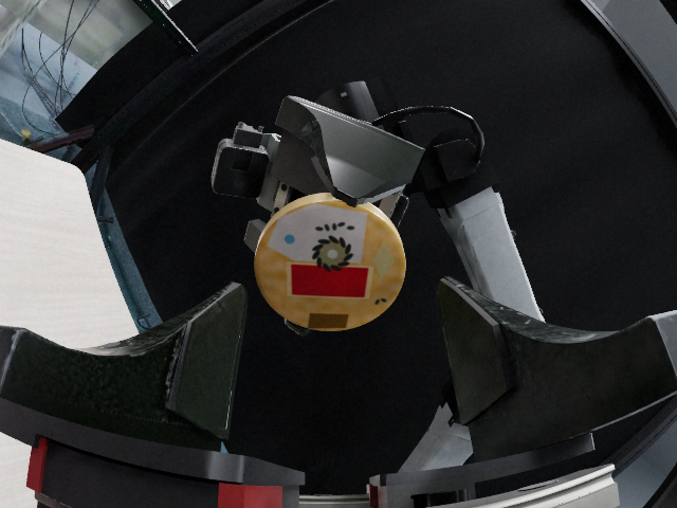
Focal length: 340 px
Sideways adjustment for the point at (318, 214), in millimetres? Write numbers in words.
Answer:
Left eight millimetres
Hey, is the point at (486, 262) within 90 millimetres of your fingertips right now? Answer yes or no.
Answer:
No
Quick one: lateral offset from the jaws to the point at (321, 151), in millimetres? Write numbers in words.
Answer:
Left eight millimetres
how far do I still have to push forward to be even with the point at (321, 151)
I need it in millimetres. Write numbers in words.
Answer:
Sixty-seven millimetres
